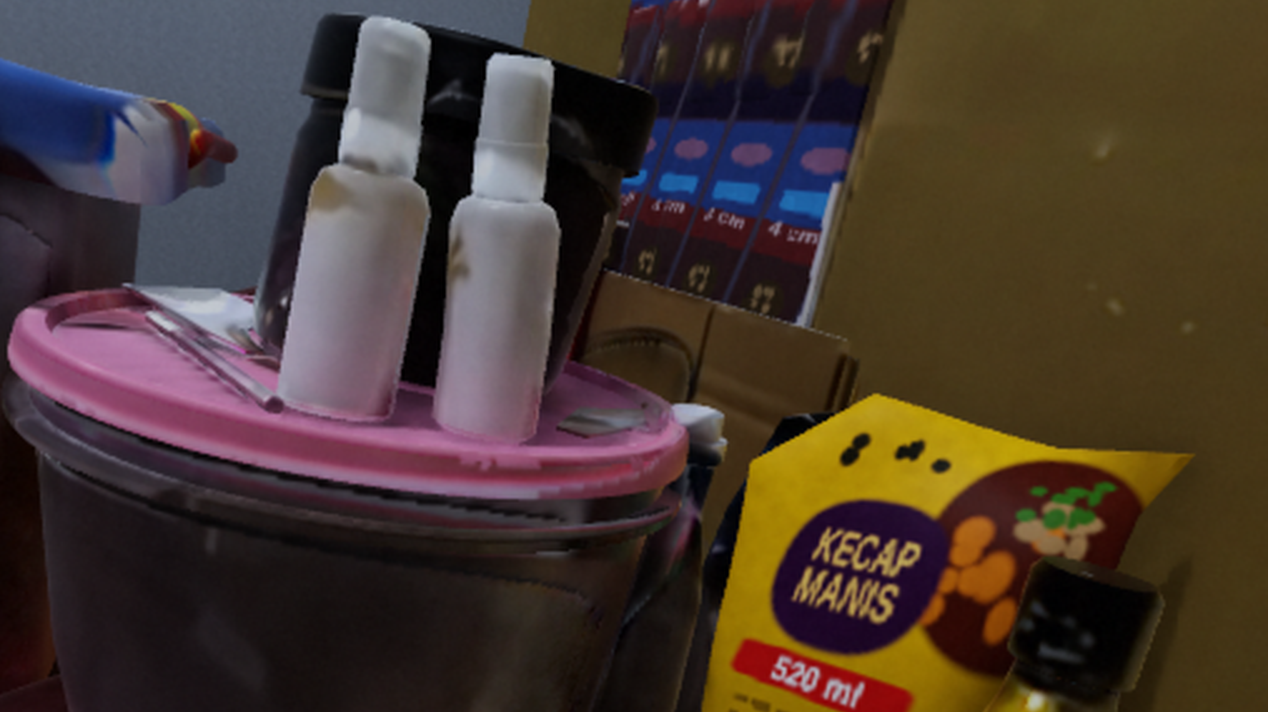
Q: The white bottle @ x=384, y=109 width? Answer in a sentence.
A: It measures about 0.031 meters.
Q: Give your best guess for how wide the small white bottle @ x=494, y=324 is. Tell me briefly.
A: Somewhere near 0.030 meters.
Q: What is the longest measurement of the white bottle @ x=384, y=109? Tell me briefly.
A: Roughly 0.103 meters.
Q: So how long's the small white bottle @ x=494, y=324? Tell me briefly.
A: About 0.082 meters.
